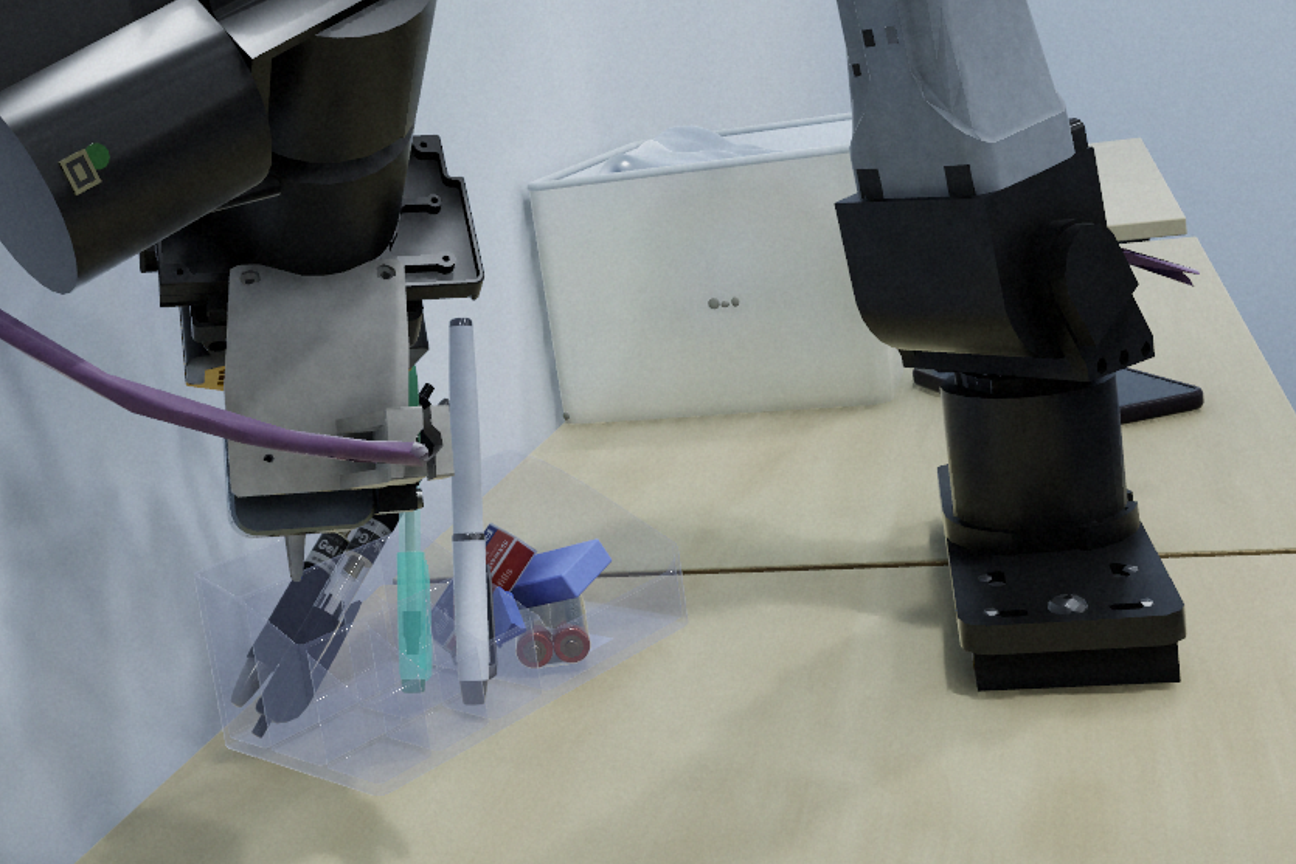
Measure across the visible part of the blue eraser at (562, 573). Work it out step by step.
Physical size ≈ 4.0 cm
Edge pixels: (513, 587), (611, 561)
Size in the image = √((611 − 513)² + (587 − 561)²) = 101 px
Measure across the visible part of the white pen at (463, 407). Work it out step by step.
Physical size ≈ 7.9 cm
Edge pixels: (460, 318), (468, 533)
Size in the image = √((468 − 460)² + (533 − 318)²) = 215 px
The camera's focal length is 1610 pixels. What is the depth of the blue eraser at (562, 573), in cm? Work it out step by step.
Distance from the camera = focal length × physical size ÷ size in the image = 1610 × 4.0 ÷ 101 = 63.8 cm
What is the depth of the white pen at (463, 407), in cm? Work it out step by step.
Distance from the camera = focal length × physical size ÷ size in the image = 1610 × 7.9 ÷ 215 = 59.2 cm
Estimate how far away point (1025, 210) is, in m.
0.545
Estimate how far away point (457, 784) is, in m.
0.529
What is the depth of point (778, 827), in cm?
46.8
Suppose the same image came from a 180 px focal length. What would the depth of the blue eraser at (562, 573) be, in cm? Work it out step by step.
Distance from the camera = focal length × physical size ÷ size in the image = 180 × 4.0 ÷ 101 = 7.1 cm
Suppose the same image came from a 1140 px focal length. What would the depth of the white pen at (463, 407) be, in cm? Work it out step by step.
Distance from the camera = focal length × physical size ÷ size in the image = 1140 × 7.9 ÷ 215 = 41.9 cm
